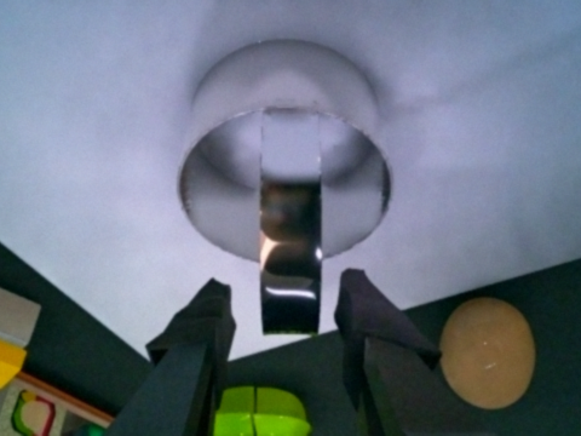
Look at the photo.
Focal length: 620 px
1. Give me the range from the camera to the spot at (465,198).
Close to 23.3 centimeters.
2. From the camera, how far is the spot at (147,149)?
Approximately 21.6 centimeters.
3. Looking at this photo, is the cookie cutter near (292,256) or the spot at (579,264) farther from where the picture was taken?
The spot at (579,264).
4. Could you check which is nearer to the camera, the spot at (306,32) or the spot at (241,314)?
The spot at (306,32).
5. Tell me: the spot at (384,397) or the spot at (350,244), which is nearer the camera?
The spot at (384,397) is nearer the lens.
6. Not the pixel distance, the real one: how far is the cookie cutter near (292,256) from the spot at (579,264)?
Around 18.2 centimeters, point to point.
7. I want to know how far the spot at (350,244) is from the spot at (384,397).
Estimated: 8.6 centimeters.
